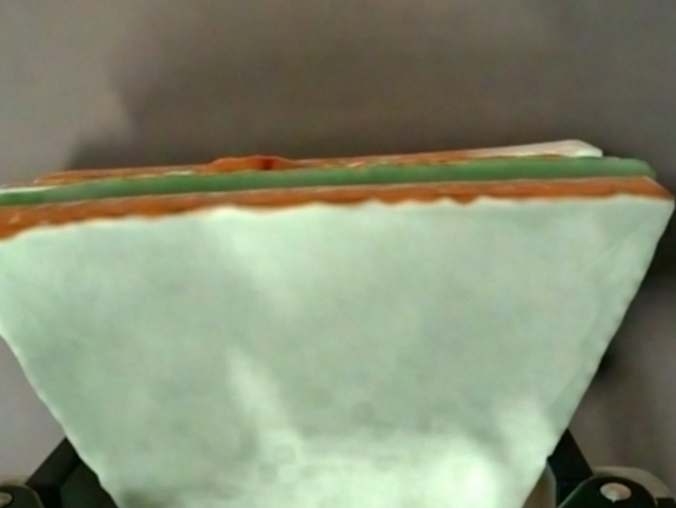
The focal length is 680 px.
front-most of the surface at (163, 358), the surface at (91, 33) = surface at (163, 358)
farther from camera (the sandwich near (282, 459) vs the surface at (358, 71)) = surface at (358, 71)
depth reading for the surface at (28, 256) (inches) = 4
the surface at (145, 80) depth (inches) = 6
the surface at (264, 70) camera range (inches) = 6
d(the surface at (264, 70), the sandwich near (282, 459)) (inches) = 3
3D distance between the surface at (598, 344) and the surface at (358, 71) (inches) = 3
